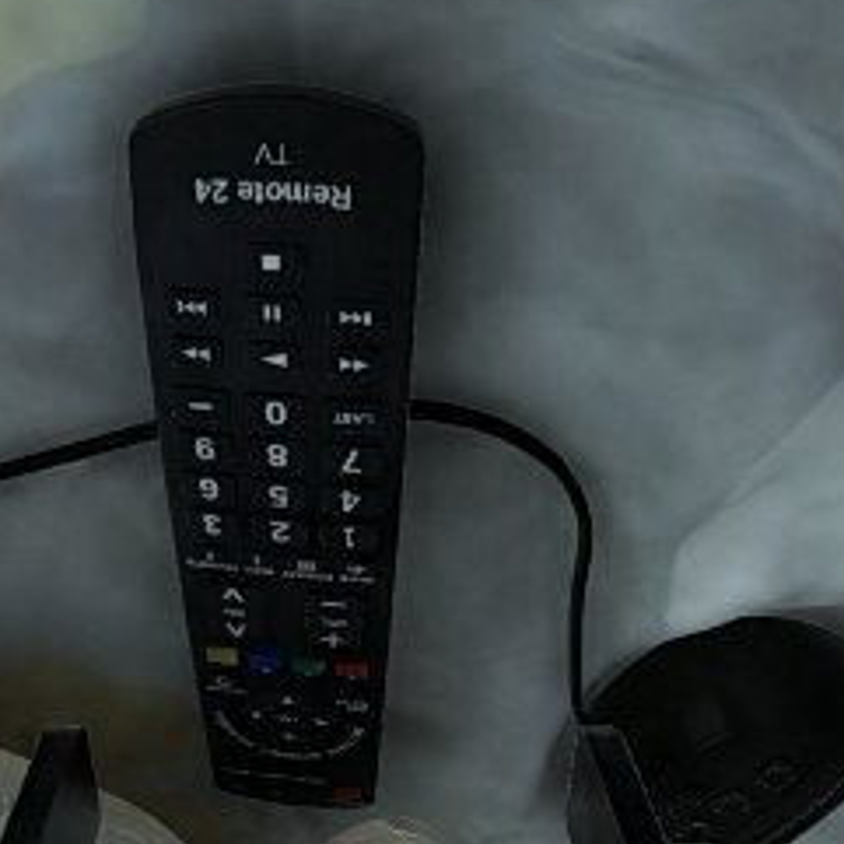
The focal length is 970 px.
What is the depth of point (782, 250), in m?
0.166
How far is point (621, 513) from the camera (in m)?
0.219
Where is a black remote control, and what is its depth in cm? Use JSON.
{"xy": [316, 369], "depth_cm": 17.5}
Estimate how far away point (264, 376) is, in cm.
17.7
